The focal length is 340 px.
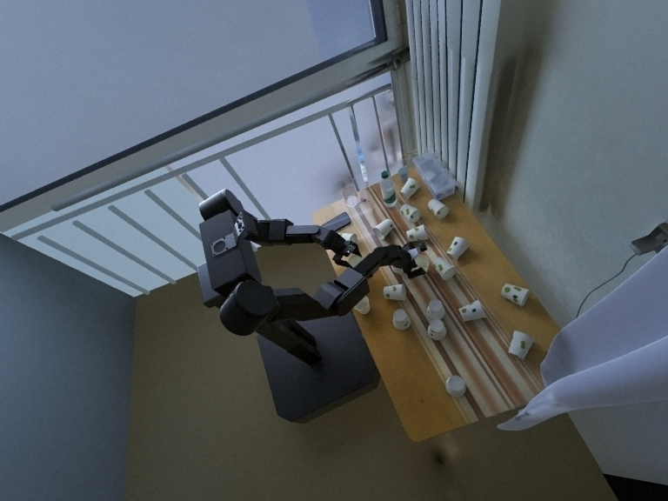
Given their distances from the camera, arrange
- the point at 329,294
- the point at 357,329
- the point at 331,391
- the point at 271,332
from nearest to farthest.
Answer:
the point at 329,294 < the point at 271,332 < the point at 331,391 < the point at 357,329

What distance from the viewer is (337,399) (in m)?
1.843

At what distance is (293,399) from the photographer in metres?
1.889

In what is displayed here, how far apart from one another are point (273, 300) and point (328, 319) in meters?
1.136

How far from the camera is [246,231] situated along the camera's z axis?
96.3 centimetres

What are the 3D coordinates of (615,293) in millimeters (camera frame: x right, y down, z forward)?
(455, 70, 550)

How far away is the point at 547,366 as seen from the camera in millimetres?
981

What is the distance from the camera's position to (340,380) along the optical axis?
187.1 centimetres

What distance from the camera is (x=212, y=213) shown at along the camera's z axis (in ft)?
3.696

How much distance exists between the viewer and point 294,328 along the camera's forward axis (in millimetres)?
1718

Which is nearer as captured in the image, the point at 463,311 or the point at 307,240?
the point at 463,311

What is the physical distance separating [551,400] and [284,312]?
713 mm

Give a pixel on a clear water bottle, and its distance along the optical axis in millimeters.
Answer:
(389, 185), 1583 millimeters

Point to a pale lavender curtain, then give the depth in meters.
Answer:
(612, 364), 0.518 meters

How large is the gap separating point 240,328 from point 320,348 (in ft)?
3.725

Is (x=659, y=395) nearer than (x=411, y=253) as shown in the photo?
Yes

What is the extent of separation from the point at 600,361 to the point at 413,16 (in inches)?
53.68

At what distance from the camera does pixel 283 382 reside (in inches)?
76.85

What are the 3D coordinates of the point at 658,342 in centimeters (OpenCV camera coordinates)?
(39.7, 11.2, 41.6)

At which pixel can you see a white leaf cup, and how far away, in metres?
(477,312), 1.312 metres
